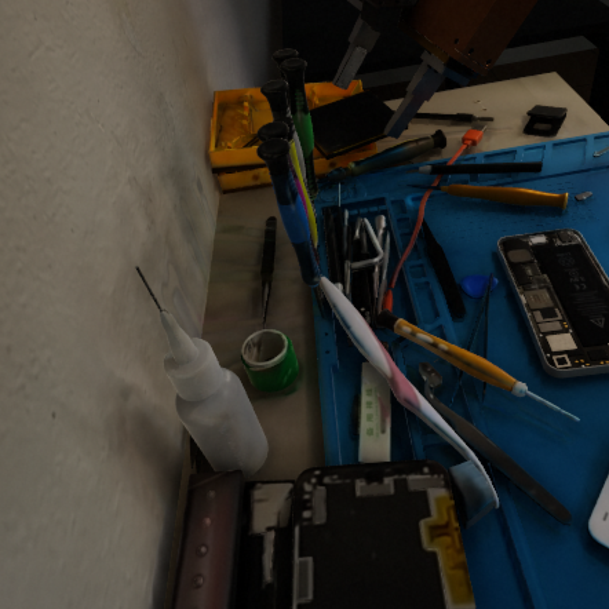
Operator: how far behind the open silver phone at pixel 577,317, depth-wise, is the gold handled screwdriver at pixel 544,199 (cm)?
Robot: It's 7.9 cm farther away.
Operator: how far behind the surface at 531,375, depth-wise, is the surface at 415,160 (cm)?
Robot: It's 18.7 cm farther away.
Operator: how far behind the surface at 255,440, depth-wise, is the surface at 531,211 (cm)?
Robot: It's 12.5 cm farther away.
